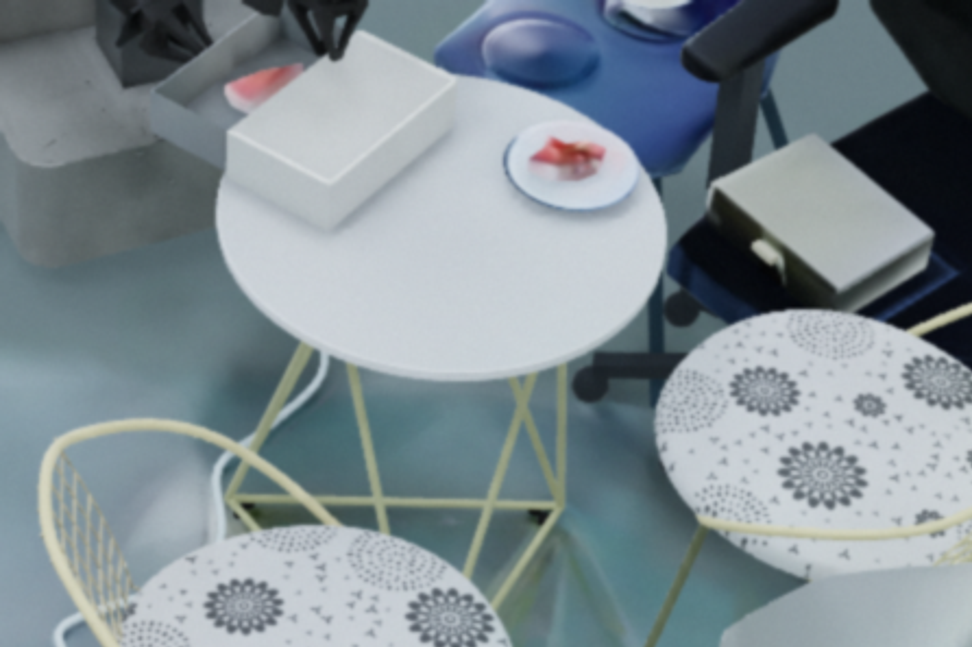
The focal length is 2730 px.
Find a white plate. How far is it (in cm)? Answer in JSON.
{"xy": [617, 179], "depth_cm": 317.8}
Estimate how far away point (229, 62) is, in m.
3.237
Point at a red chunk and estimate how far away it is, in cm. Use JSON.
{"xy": [548, 160], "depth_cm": 315.7}
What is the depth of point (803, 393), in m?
3.209
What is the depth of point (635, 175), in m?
3.172
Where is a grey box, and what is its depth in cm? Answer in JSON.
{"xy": [811, 253], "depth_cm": 338.9}
